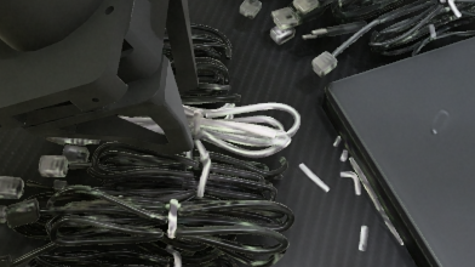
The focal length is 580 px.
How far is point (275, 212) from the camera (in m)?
0.270
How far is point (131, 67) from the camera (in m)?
0.213
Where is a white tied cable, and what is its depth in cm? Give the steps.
Pixel: (245, 134)
Edges: (241, 107), (243, 156)
Span in pixels = √((243 − 241)² + (156 − 107)²) = 49 px
Physical span ≈ 2.5 cm
Distance = focal length × physical span / span in pixels = 580 × 2.5 / 49 = 29.6 cm
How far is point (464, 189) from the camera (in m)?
0.296
